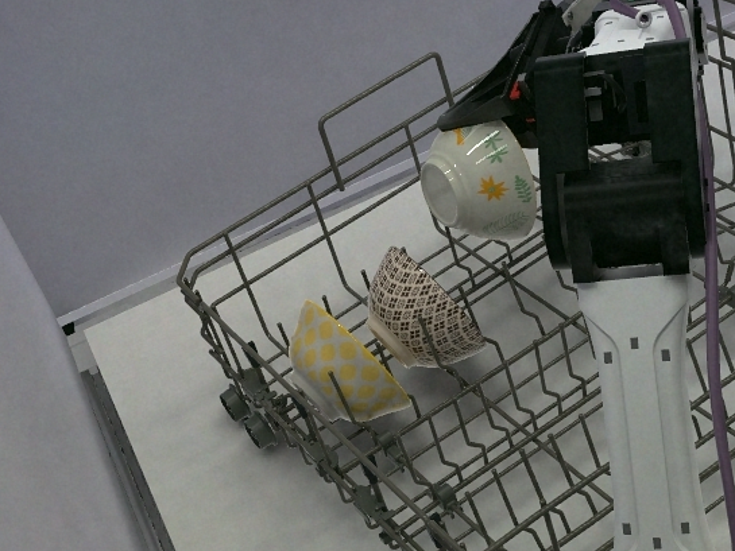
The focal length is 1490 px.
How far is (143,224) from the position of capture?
1.515m

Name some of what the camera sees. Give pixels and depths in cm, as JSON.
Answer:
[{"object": "yellow patterned bowl", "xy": [368, 399], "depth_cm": 119.2}, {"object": "brown patterned bowl", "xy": [395, 307], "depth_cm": 121.4}, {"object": "white bowl", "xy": [486, 173], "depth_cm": 118.7}, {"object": "grey metal dish rack", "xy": [254, 392], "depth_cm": 124.1}]

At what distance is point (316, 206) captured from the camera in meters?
1.332

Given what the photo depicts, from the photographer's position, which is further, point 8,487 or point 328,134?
point 328,134

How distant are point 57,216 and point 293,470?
1.266 feet

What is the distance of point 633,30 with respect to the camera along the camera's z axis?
3.083 ft

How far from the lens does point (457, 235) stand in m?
1.473

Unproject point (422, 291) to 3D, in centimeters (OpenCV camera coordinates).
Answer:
(4.5, 1.3, 120.3)

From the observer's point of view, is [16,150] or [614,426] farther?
[16,150]

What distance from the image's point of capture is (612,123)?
887 millimetres

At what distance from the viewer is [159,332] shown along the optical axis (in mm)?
1475

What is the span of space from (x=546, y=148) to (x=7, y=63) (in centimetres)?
68.7

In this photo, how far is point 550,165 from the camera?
85.4 cm

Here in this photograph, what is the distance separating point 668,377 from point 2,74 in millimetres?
774

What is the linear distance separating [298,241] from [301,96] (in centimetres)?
14.9

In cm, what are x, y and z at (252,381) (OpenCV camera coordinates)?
(-9.6, 9.0, 125.2)

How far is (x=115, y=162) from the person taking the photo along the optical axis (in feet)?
4.812

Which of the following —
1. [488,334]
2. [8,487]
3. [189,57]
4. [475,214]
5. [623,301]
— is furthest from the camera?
[189,57]
